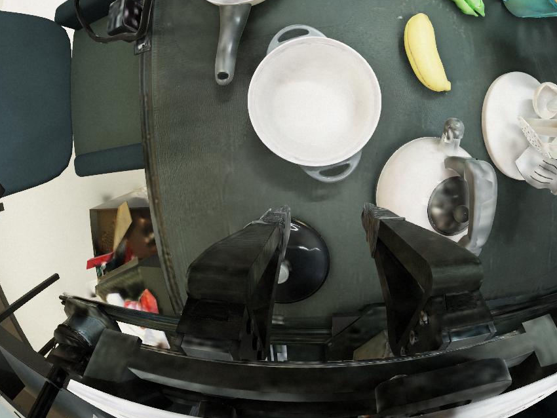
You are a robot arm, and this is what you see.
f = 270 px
**Question:** Measure the straight-line distance from the white kettle @ 426,160 to the white pot @ 301,123. Answer in a sentence.
**Answer:** The actual distance between the white kettle @ 426,160 and the white pot @ 301,123 is close to 0.132 m.

**Question:** distance camera the white kettle @ 426,160
Answer in a sentence.
**Answer:** Relative to the camera, the white kettle @ 426,160 sits at a depth of 0.216 m.

**Question:** Check which of the yellow banana @ 414,29 and the spot at pixel 382,335 is farther from the camera. Answer in a sentence.
**Answer:** Comparing the spot at pixel 382,335 and the yellow banana @ 414,29, the more distant object is the spot at pixel 382,335.

**Question:** distance the teal basket @ 524,2 and the spot at pixel 246,98
Answer in a sentence.
**Answer:** The estimated distance from the spot at pixel 246,98 to the teal basket @ 524,2 is 0.355 m.

